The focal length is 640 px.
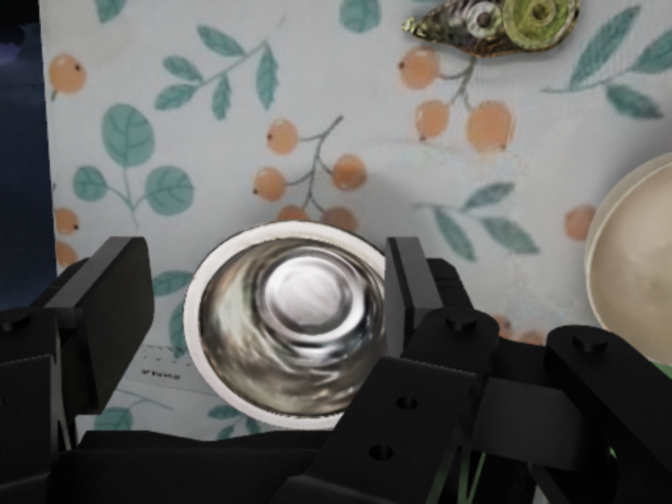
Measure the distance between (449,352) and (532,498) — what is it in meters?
0.392

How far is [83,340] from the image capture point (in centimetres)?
11.0

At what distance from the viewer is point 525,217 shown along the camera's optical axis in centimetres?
36.5

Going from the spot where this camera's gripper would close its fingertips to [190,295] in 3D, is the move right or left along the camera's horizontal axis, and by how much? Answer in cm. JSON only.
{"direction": "left", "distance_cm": 6.4}

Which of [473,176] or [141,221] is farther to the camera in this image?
[141,221]

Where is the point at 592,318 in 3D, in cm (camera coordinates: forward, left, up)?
(38.7, -15.6, -4.0)

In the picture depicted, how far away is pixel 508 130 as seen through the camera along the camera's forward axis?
1.138ft

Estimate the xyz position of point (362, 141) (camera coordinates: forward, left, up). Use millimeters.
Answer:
(355, -15, 62)

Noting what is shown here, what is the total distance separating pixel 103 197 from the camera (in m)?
0.379

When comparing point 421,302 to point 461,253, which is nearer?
point 421,302

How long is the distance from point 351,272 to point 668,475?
12.48 inches

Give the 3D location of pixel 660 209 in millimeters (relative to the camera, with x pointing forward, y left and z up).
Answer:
(352, -179, 24)

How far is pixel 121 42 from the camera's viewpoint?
0.344m

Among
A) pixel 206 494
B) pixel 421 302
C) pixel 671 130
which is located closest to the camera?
pixel 206 494

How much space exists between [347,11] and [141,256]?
0.234 m

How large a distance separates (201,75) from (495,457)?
30.3 cm

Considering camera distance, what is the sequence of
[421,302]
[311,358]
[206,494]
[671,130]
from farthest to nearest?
[311,358] > [671,130] > [421,302] > [206,494]

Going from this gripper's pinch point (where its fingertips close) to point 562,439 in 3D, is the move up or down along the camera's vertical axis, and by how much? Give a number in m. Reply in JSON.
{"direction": "down", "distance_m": 0.021}

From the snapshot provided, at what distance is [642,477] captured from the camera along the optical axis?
75 millimetres

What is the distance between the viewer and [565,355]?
92 mm

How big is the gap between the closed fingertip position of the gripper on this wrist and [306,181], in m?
0.229

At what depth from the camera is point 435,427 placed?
0.069 metres

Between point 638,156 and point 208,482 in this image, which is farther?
point 638,156

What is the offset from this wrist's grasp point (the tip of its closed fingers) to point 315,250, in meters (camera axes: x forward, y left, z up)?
(0.238, -0.003, 0.008)

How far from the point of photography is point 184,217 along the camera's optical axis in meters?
0.381

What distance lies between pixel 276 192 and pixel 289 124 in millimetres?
41

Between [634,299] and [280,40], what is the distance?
0.244 meters
